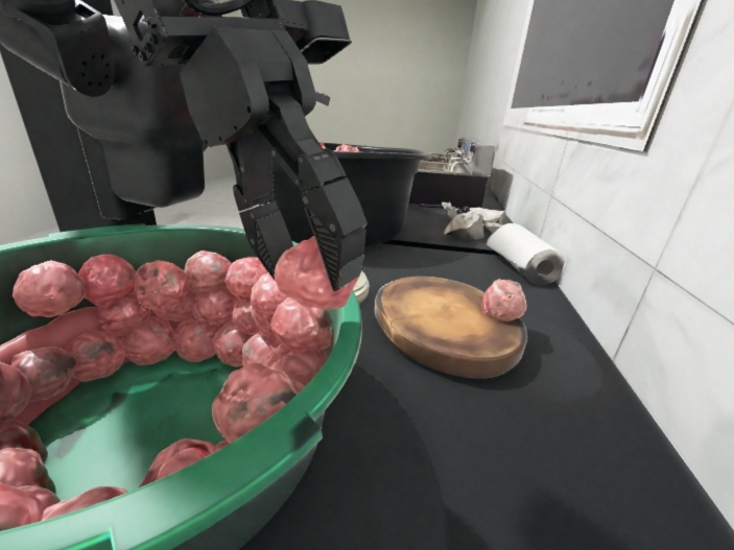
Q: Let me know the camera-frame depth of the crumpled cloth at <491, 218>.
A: 1110 millimeters
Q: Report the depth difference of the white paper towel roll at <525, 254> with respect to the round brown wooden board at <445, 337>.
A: 265 millimeters
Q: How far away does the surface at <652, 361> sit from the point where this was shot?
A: 458 millimeters
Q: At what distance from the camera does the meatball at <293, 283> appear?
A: 254 millimeters
